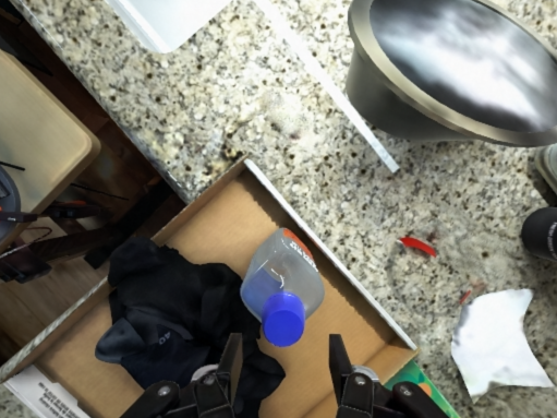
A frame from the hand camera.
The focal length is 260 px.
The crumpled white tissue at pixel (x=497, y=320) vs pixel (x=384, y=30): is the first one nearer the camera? no
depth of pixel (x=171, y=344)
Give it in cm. about 30.7 centimeters
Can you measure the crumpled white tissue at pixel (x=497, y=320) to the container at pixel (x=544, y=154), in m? about 0.229 meters
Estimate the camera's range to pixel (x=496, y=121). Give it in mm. about 171 millimeters
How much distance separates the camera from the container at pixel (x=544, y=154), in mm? about 318 millimeters
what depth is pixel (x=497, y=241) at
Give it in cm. about 34.5 centimeters
